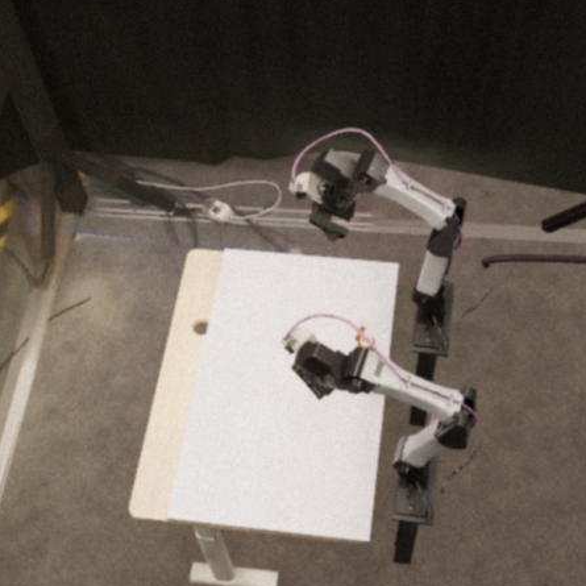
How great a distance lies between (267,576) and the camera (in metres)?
2.857

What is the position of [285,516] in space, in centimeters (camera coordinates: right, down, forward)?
(-1.9, 54.1, 228.9)

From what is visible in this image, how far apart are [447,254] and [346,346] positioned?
1.458ft

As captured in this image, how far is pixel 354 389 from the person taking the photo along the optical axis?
1.893 metres

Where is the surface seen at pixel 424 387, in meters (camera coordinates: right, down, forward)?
(0.264, 0.190, 1.896)

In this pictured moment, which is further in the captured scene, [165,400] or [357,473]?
[165,400]

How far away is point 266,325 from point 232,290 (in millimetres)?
150

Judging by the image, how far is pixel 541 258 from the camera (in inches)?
71.25

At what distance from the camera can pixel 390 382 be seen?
6.194 feet

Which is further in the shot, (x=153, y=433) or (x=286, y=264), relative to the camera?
(x=286, y=264)

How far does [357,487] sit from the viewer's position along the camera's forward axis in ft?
7.600

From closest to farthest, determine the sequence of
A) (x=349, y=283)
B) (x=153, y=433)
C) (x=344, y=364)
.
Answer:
(x=344, y=364)
(x=153, y=433)
(x=349, y=283)

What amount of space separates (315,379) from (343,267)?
26.99 inches

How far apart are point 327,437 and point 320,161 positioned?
2.316ft

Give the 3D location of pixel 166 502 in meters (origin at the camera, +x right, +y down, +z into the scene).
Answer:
(-0.311, 0.515, 2.346)

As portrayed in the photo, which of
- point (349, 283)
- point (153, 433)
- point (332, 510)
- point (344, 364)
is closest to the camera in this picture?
point (344, 364)

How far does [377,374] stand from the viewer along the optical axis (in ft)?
6.186

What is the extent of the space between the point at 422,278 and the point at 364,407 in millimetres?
363

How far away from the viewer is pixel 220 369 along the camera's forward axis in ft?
8.226

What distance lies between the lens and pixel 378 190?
212.8 cm

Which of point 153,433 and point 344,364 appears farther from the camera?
point 153,433

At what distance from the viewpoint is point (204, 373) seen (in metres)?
2.504

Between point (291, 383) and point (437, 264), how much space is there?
502 mm
